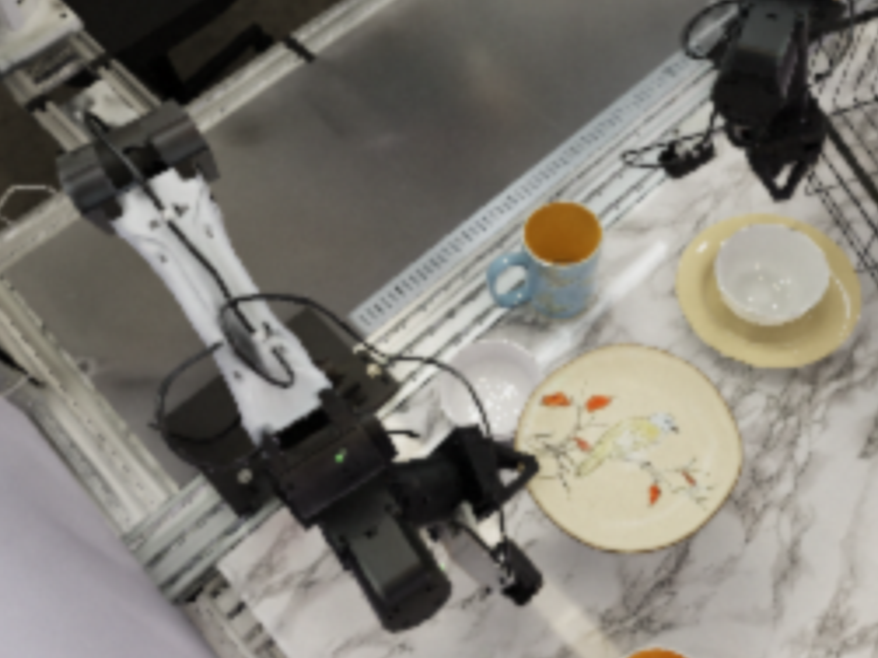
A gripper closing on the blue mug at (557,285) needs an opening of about 10 centimeters.
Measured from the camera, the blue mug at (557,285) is 87 centimeters away.
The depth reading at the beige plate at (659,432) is 76 centimeters.
